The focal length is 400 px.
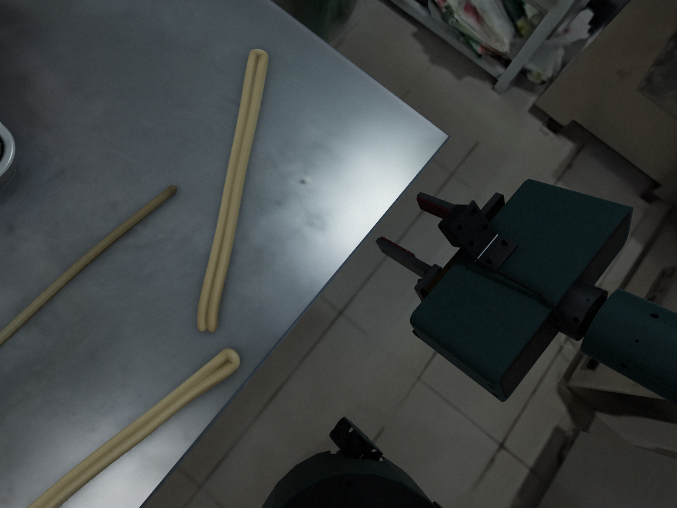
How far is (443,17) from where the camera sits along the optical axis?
1310 mm

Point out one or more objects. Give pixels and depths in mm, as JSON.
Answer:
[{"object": "folded dough strand", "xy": [242, 151], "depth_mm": 464}, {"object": "long pale dough strand", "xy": [32, 307], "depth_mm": 406}]

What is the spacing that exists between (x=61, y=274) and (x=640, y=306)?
0.50m

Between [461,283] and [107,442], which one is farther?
[107,442]

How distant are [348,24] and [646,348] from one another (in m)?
1.42

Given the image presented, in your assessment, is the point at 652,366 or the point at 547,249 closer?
the point at 652,366

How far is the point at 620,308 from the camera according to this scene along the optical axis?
0.764ft

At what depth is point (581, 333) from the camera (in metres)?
0.27

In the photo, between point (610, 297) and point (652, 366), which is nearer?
point (652, 366)

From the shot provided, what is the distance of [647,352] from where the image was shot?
219mm

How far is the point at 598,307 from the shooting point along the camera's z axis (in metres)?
0.25

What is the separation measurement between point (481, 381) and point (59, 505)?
0.40 meters

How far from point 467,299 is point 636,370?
99mm

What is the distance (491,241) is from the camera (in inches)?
11.48

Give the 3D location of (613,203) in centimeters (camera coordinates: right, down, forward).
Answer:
(18.7, -3.4, 27.3)

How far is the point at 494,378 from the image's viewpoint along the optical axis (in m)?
0.24

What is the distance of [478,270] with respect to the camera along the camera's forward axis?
11.28 inches

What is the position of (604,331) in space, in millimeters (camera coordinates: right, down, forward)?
(155, 45, 234)
